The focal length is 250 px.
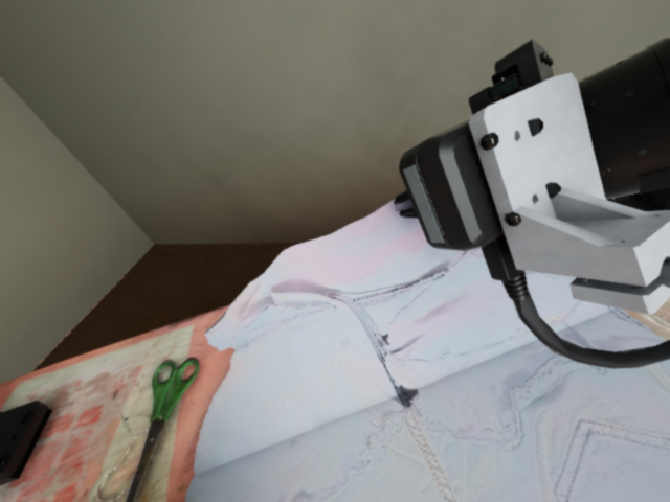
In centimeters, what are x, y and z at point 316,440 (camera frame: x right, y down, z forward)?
(-1.7, 17.4, 22.5)

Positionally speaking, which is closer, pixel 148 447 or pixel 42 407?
pixel 148 447

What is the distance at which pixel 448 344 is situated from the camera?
240 millimetres

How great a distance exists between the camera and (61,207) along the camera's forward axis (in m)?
1.350

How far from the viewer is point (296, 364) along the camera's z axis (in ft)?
0.754

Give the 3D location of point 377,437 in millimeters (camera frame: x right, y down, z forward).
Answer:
(38, 166, 218)

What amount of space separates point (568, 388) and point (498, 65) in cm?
27.2

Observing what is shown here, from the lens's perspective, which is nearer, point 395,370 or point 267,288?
point 267,288

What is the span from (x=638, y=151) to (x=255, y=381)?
0.916 feet

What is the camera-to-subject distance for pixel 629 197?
355mm

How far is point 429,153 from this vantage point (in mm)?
78

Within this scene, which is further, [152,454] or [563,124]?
[152,454]

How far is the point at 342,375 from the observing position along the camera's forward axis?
0.233m

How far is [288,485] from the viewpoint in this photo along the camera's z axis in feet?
0.676

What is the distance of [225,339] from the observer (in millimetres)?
219

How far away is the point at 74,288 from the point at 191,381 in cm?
173.4

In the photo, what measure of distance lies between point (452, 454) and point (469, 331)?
103 millimetres
